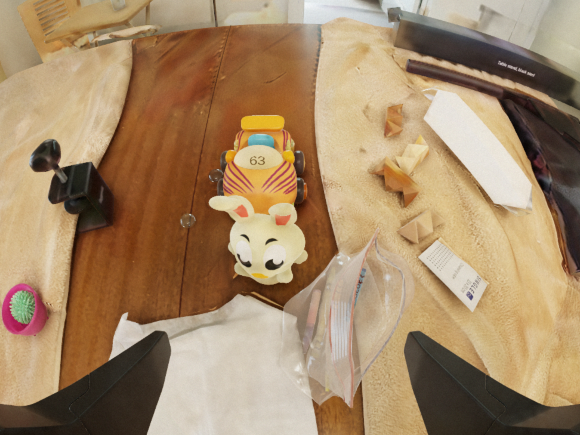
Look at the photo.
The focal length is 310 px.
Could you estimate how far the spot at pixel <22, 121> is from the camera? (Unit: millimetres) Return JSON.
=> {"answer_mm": 436}
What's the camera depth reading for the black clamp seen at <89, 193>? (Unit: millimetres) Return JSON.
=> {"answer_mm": 281}
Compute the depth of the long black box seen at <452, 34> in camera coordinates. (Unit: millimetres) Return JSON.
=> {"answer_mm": 486}
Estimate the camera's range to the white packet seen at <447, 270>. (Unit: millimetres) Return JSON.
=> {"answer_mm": 283}
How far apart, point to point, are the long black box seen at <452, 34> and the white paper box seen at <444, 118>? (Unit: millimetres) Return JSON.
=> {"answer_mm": 308}
